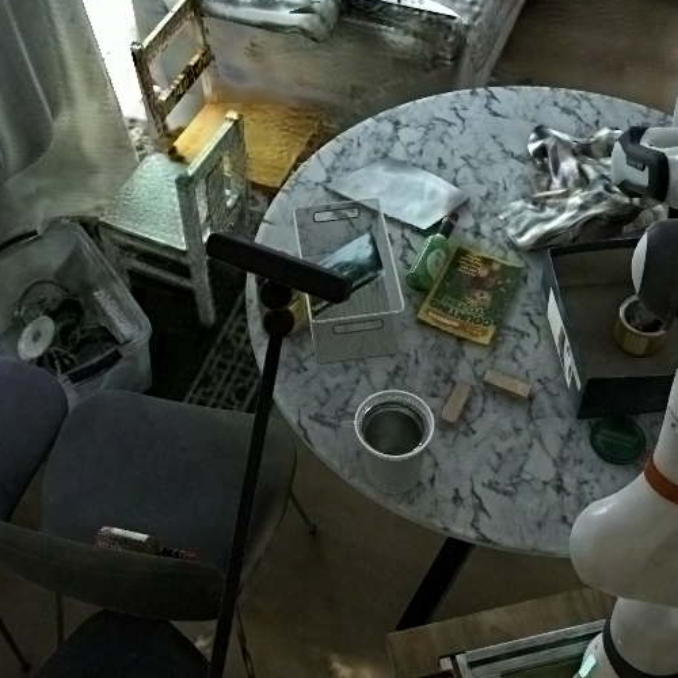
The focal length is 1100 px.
The 3D distance between the book at 475,303 and the flat sheet at 406,182 comes to 0.3 meters.
The photo places the flat sheet at a depth of 2.1 meters.
